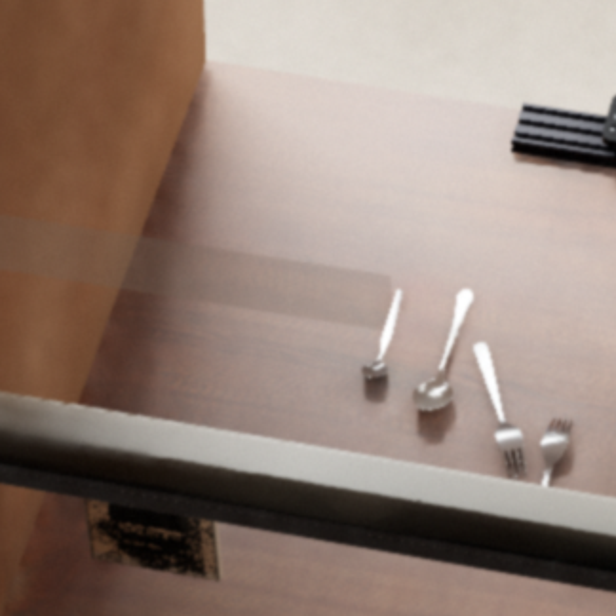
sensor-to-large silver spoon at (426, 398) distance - 442 cm
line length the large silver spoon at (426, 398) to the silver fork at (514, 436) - 11 cm
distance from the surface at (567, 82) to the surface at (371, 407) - 141 cm
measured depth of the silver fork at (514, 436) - 437 cm
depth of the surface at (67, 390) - 439 cm
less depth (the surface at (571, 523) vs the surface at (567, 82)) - The surface at (571, 523)
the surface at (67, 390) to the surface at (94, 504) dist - 34 cm
